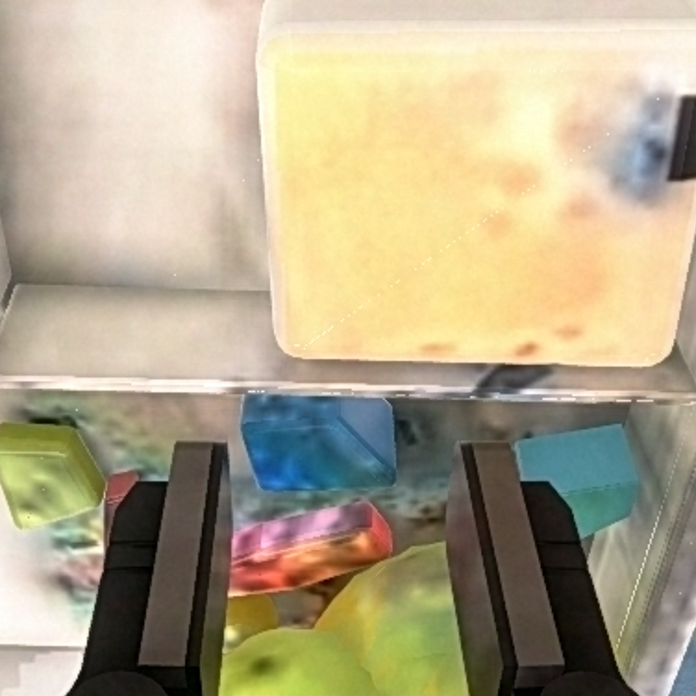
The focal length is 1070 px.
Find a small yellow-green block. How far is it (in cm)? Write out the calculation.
Location: (24, 461)
Edge pixels: (0, 481), (88, 452)
Size in the image = √((88 − 0)² + (481 − 452)²) = 93 px
True size ≈ 1.5 cm
Distance = focal length × true size ÷ size in the image = 1070 × 1.5 ÷ 93 = 17.3 cm
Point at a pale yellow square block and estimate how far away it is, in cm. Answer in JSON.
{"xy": [380, 108], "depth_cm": 11.8}
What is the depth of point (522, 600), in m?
0.120
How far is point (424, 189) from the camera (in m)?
0.125
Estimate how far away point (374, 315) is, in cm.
13.6
